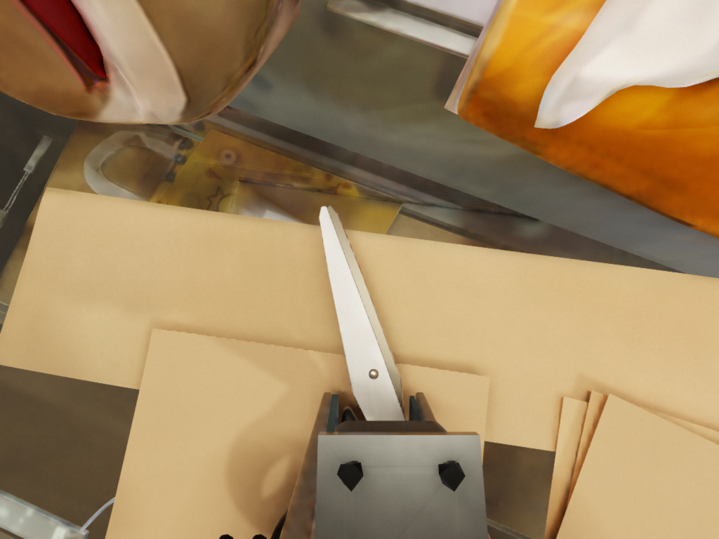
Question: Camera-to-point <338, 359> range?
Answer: about 0.171 meters

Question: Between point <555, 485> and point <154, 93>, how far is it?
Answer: about 0.278 meters

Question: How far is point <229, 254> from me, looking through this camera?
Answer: about 0.186 meters

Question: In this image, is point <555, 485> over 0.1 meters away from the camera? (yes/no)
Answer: yes

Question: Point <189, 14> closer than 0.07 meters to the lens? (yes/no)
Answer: no

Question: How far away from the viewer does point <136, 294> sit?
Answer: about 0.183 meters

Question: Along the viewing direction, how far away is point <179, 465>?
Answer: about 0.165 meters

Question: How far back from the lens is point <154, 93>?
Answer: about 0.149 meters

